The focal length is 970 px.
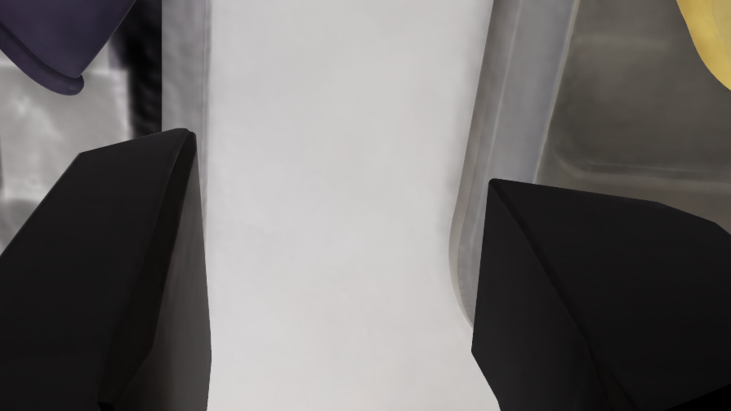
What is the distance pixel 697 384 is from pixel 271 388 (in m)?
0.158

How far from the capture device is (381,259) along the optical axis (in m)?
0.195

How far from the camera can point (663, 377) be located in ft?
0.209

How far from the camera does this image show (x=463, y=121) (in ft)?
0.589

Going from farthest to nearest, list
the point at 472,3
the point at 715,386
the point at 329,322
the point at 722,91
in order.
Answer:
the point at 722,91 → the point at 329,322 → the point at 472,3 → the point at 715,386

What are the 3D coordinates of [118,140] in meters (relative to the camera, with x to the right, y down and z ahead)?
(-0.045, -0.012, 0.174)

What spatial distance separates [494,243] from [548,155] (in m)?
0.162

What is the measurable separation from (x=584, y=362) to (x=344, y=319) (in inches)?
5.41

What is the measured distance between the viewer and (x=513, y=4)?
0.535 ft

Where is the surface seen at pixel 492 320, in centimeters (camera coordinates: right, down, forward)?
(1.2, 1.1, 9.1)

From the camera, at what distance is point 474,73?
0.175 meters

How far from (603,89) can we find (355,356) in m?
0.095

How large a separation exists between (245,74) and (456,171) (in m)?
0.044

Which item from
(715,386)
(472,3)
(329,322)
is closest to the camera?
(715,386)

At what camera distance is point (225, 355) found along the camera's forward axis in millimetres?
208

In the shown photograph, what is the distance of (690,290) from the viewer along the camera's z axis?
7.3 cm

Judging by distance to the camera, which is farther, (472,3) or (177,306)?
(472,3)

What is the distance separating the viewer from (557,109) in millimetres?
248

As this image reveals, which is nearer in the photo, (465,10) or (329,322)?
(465,10)

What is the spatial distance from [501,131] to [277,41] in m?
0.043

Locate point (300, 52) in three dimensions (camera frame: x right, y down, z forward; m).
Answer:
(-0.012, -0.027, 0.171)

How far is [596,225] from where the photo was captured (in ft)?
0.268

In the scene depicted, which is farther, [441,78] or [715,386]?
[441,78]
